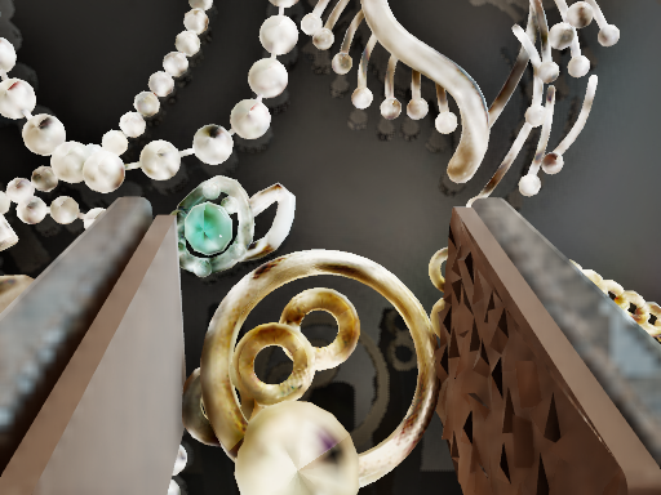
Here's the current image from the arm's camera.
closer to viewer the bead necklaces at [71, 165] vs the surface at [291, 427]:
The surface at [291, 427].
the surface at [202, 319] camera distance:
4.6in.
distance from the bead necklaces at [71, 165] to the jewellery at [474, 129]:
2.4in.
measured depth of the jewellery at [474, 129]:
4.7in.
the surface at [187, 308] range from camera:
4.7in.
